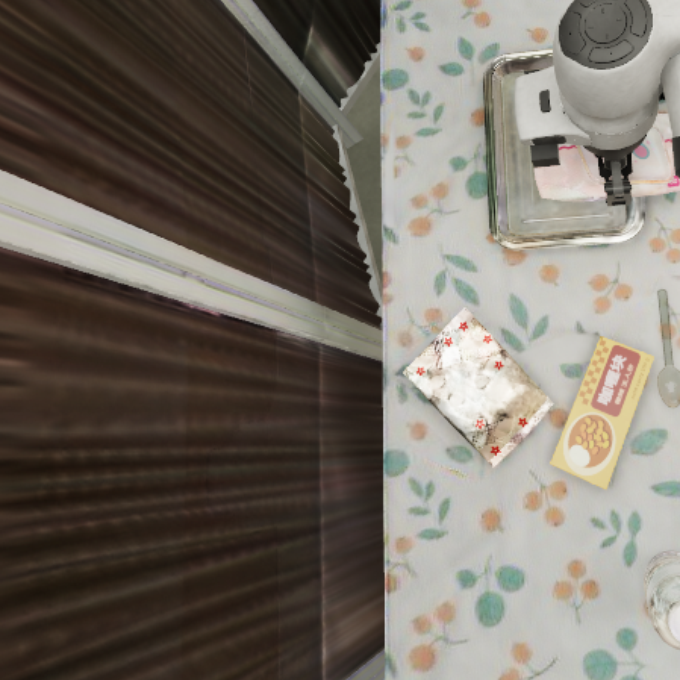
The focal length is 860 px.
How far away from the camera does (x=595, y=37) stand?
584mm

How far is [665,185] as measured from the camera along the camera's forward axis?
865 mm

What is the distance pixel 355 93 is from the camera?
5.738 feet

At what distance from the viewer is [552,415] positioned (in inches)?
38.57

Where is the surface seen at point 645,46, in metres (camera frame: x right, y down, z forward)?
(0.218, -0.209, 0.570)

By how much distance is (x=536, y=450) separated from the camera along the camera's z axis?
98.1 cm

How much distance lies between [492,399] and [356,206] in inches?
32.47

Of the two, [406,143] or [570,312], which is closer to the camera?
[570,312]

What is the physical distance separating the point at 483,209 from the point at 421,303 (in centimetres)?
13.6

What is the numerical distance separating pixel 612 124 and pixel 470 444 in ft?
1.46

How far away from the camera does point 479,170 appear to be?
1.03m

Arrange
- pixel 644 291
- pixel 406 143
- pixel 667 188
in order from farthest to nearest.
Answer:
pixel 406 143
pixel 644 291
pixel 667 188

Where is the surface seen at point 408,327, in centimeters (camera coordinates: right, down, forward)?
(8.3, -1.7, 104.3)

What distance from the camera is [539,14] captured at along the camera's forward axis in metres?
1.02

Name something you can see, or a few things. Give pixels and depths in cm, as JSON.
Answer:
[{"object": "snack bag", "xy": [499, 402], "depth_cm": 96.7}, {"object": "yellow snack package", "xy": [606, 429], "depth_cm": 93.6}]

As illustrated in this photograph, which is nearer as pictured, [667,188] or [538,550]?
[667,188]

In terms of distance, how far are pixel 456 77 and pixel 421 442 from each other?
0.45 meters

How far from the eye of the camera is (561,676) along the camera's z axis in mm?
950
